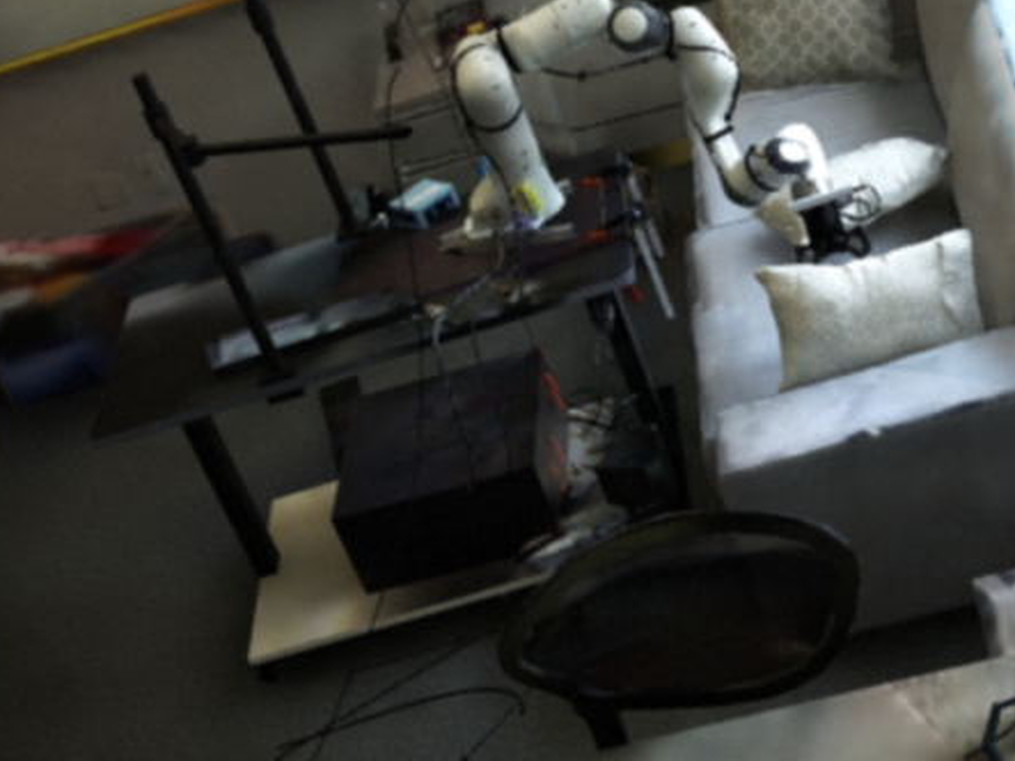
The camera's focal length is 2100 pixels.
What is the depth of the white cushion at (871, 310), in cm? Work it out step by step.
True span ≈ 39.7 cm
Edges: (777, 329), (976, 290)
Apparent span = √((976 - 777)² + (329 - 290)²) = 203 px
Depth = focal length × true span / apparent span = 2100 × 39.7 / 203 = 410.7 cm
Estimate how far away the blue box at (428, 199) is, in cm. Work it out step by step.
True span ≈ 15.0 cm
Edges: (397, 222), (451, 183)
Apparent span = √((451 - 397)² + (222 - 183)²) = 67 px
Depth = focal length × true span / apparent span = 2100 × 15.0 / 67 = 470.1 cm
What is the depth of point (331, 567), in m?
4.85
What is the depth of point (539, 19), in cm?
427.3
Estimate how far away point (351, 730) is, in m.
4.50
